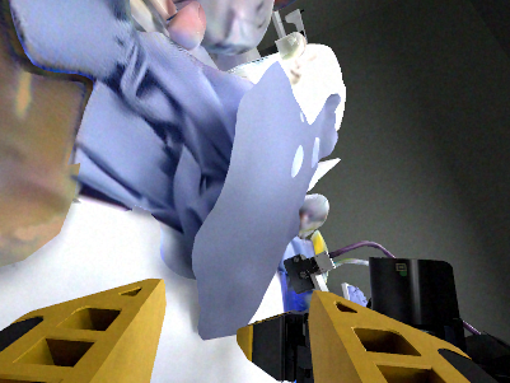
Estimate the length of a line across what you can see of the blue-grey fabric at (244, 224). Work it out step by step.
Physical span ≈ 32.8 cm
Edge pixels: (199, 334), (297, 100)
Span in pixels = √((297 − 199)² + (334 − 100)²) = 254 px
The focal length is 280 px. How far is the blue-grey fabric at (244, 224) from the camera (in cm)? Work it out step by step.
Depth = focal length × physical span ÷ span in pixels = 280 × 32.8 ÷ 254 = 36.2 cm
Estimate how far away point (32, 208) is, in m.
0.178
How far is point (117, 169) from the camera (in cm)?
26.4
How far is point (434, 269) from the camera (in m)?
0.267
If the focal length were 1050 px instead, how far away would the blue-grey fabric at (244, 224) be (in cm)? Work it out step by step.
Depth = focal length × physical span ÷ span in pixels = 1050 × 32.8 ÷ 254 = 135.6 cm
